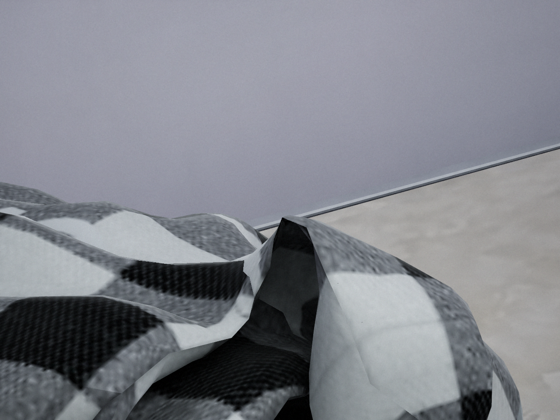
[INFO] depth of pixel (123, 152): 110 cm
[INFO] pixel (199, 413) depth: 51 cm
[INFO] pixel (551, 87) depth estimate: 119 cm
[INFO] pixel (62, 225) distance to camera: 62 cm
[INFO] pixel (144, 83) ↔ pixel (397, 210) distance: 14 cm
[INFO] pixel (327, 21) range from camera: 112 cm
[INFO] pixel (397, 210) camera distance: 111 cm
